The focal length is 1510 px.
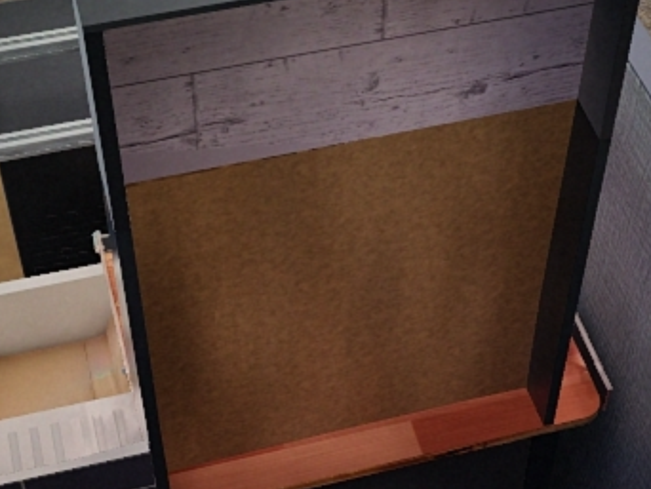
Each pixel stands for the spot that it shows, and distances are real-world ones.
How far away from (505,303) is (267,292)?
0.695 ft

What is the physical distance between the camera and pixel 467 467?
133.2 cm

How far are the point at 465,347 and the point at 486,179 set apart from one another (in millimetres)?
204

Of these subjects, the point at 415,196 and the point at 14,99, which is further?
the point at 14,99

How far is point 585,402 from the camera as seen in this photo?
4.305ft

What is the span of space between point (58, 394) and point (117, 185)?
54.9 centimetres

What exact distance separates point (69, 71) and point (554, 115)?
798mm

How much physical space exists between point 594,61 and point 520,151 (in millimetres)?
101

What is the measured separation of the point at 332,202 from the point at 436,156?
0.265 feet

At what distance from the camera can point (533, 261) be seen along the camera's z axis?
46.71 inches

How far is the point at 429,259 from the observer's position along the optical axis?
1.149m

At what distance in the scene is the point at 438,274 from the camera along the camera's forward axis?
116.7 centimetres

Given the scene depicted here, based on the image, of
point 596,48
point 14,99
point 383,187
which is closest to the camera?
point 596,48

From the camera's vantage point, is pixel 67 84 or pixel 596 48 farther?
pixel 67 84

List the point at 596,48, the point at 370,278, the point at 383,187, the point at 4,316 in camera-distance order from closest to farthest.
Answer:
1. the point at 596,48
2. the point at 383,187
3. the point at 370,278
4. the point at 4,316

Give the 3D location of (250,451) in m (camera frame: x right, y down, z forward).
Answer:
(-0.064, 0.175, 1.279)

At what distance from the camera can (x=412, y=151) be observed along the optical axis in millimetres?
1051

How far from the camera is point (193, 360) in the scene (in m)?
1.161

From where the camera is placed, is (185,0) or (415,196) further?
(415,196)

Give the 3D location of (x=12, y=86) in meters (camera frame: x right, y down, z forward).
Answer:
(-0.351, -0.177, 1.695)

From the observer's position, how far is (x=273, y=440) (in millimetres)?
1276

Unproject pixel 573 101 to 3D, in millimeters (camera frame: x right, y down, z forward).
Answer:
(175, -100, 1057)

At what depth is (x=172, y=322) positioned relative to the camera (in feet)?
3.673
